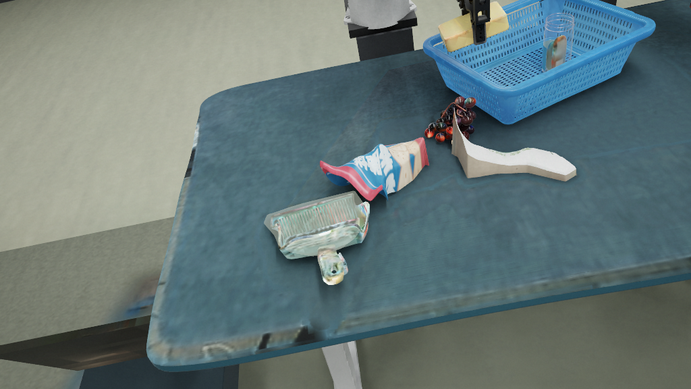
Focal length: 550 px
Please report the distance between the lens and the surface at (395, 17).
It's roughly 133.9 cm from the lens.

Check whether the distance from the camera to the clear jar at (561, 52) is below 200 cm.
yep

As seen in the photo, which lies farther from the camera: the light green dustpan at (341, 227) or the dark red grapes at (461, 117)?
It would be the dark red grapes.

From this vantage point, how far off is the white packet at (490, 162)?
I'd say 88.6 cm.

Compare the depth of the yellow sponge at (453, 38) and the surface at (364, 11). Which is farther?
The surface at (364, 11) is the more distant one.

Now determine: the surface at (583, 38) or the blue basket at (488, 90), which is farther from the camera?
the surface at (583, 38)

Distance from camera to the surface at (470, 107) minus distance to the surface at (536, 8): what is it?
-21.3 cm, approximately.

